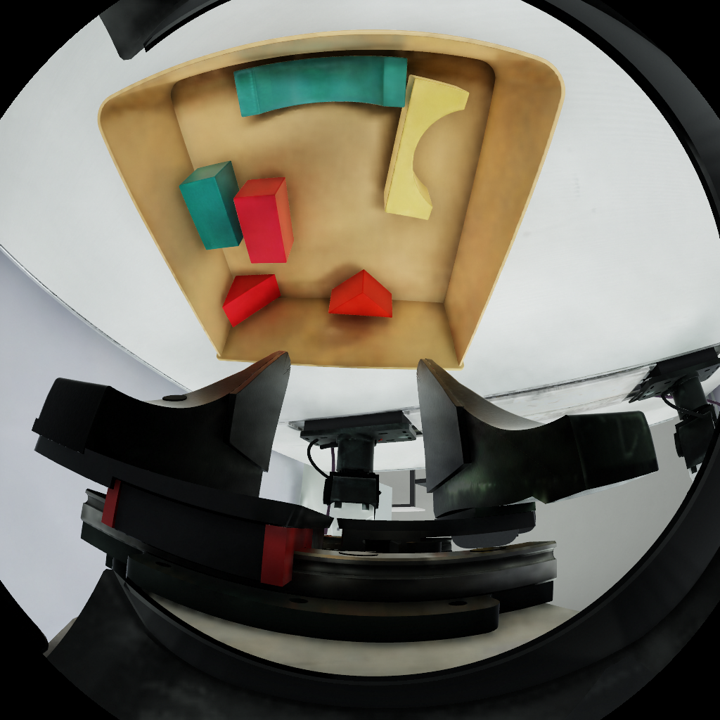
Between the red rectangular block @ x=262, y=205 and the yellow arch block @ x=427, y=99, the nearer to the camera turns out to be the yellow arch block.
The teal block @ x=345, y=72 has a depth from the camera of 9.2 cm.
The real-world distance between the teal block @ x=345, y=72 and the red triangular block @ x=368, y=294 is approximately 14.5 cm.
